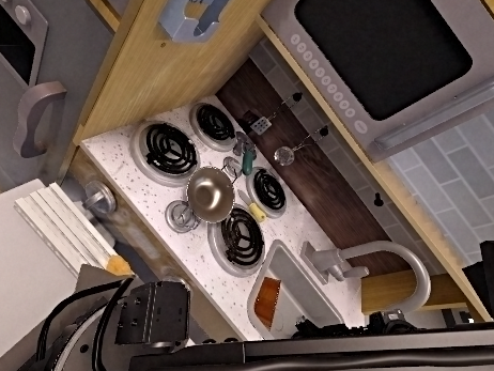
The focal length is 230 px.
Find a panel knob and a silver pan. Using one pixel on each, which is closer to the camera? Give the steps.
Panel knob: at (98, 199), depth ~ 34.2 cm
Silver pan: at (209, 195), depth ~ 42.7 cm
Depths: 34.2 < 42.7
Closer to the camera: panel knob
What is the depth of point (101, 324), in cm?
14.0
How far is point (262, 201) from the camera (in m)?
0.517
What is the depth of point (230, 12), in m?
0.307
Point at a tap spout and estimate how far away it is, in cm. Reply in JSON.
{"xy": [426, 289], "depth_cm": 39.5}
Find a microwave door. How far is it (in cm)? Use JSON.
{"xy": [345, 30], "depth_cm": 33.7}
